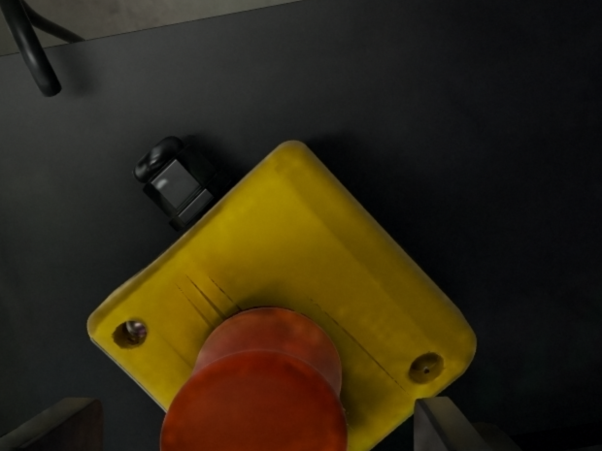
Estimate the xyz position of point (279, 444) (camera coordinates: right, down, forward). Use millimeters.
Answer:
(-4, 42, 134)

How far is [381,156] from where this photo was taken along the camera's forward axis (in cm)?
22.6

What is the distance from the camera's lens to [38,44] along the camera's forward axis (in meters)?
0.198

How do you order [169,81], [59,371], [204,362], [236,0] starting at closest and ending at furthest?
1. [204,362]
2. [169,81]
3. [59,371]
4. [236,0]

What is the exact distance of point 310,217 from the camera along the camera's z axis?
169mm

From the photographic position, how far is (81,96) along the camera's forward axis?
22.2 cm

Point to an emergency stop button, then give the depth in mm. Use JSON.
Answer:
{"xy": [324, 370], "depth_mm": 148}

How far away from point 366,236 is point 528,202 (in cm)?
8.0

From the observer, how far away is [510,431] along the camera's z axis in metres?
0.250

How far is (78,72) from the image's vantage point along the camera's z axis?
22.0 centimetres

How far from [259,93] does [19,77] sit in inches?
2.95

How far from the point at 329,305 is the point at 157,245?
0.273 ft

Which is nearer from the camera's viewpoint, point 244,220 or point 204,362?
point 204,362

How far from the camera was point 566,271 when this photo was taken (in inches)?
9.27

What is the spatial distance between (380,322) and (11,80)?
0.138 metres

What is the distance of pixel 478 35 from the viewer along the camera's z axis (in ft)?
0.712

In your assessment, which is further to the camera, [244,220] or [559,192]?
[559,192]

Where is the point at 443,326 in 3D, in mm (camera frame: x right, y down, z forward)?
(36, 26, 179)
